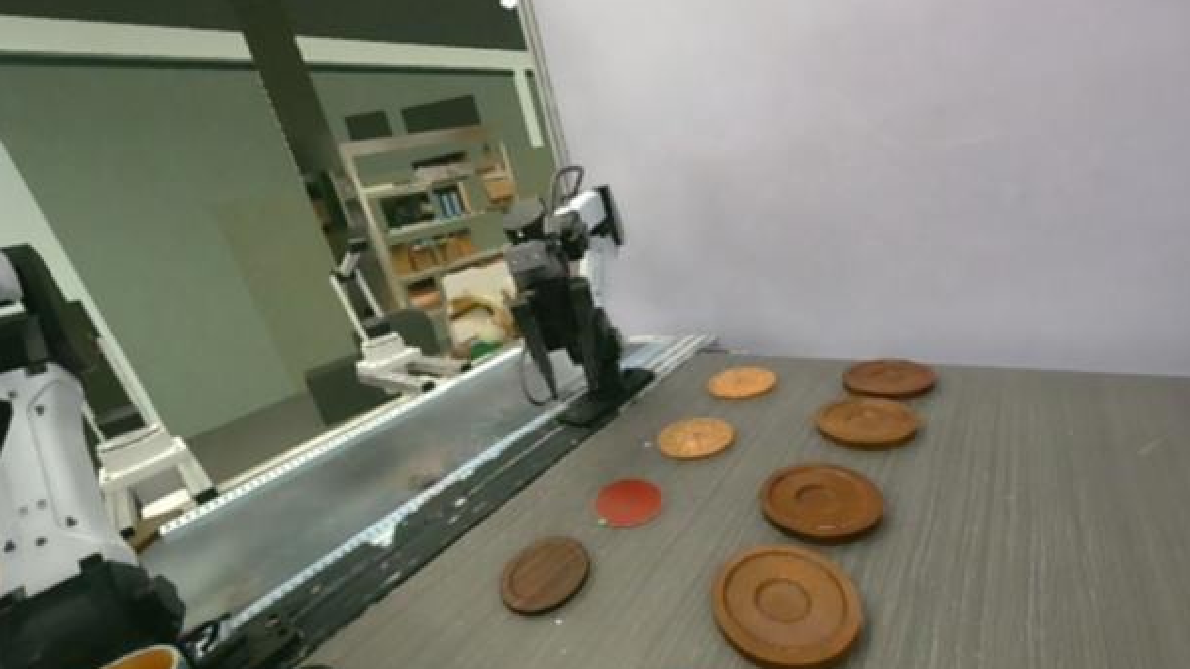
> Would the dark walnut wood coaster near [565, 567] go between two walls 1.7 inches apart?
No
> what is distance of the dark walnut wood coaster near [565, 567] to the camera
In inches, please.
Approx. 17.7 inches
